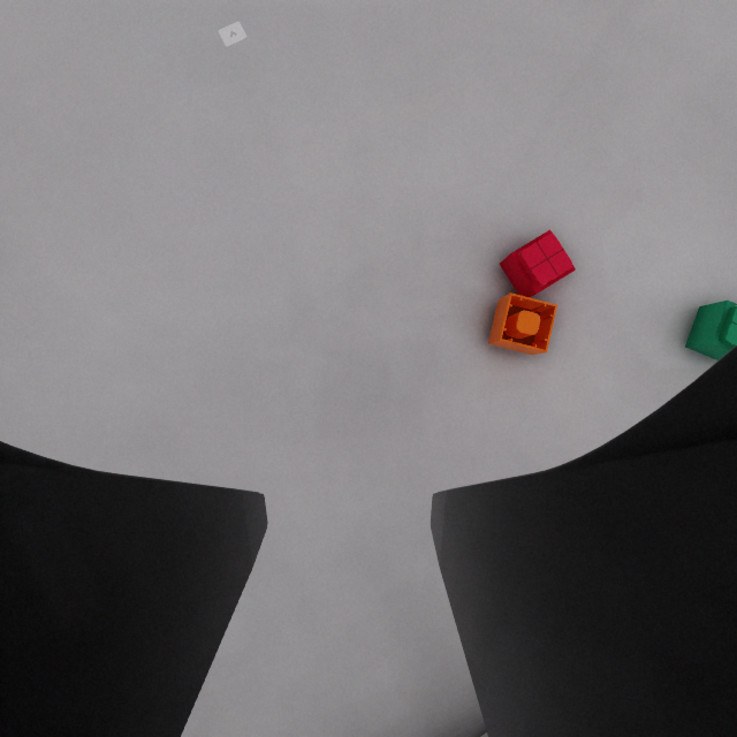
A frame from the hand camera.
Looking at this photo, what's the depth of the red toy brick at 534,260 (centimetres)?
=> 22.0 centimetres
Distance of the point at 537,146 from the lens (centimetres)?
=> 24.9 centimetres
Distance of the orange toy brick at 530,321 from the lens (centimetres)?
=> 21.8 centimetres
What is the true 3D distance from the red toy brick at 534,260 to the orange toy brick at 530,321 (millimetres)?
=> 40 millimetres
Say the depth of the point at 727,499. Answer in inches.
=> 0.8 inches
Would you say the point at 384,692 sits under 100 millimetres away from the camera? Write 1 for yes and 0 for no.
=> 0
